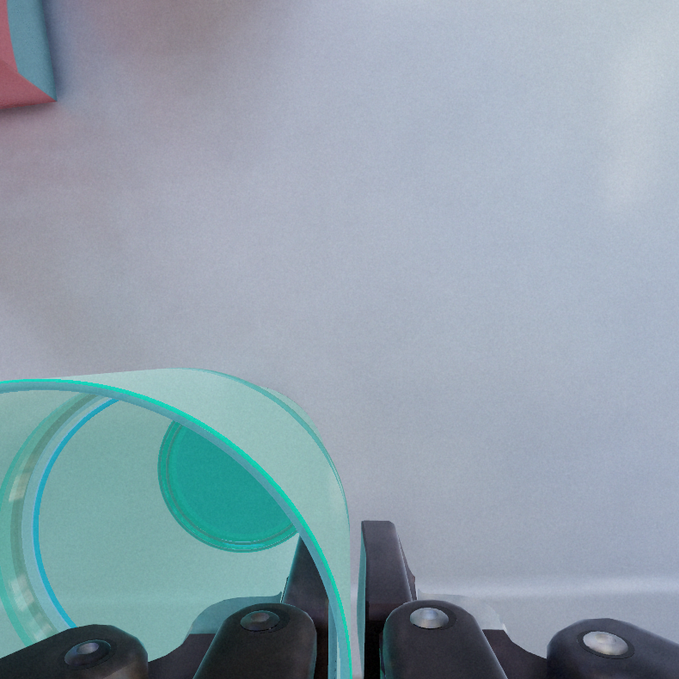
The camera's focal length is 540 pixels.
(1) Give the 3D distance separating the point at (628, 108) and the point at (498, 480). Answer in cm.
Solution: 15.2
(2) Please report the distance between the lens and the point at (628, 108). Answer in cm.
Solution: 21.1
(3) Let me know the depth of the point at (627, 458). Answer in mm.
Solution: 216
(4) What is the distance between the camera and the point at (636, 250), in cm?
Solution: 21.3
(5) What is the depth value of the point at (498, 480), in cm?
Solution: 21.6
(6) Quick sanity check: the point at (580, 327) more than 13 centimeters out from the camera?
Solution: yes
